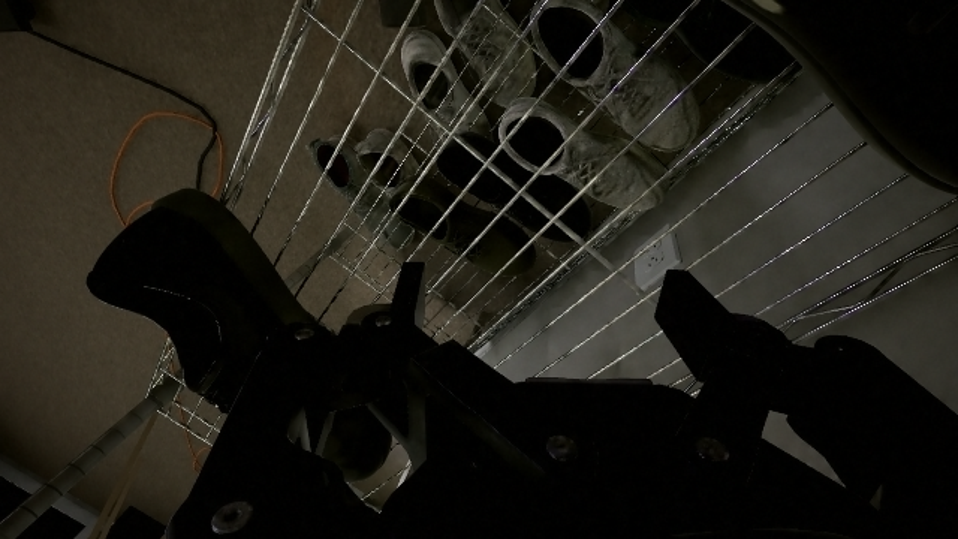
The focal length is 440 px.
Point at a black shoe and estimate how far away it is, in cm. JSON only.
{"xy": [168, 267], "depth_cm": 33.2}
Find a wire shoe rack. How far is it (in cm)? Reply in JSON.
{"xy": [270, 81], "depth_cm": 30.8}
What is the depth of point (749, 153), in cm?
60.5
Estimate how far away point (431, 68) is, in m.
0.811
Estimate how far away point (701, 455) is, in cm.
7.2
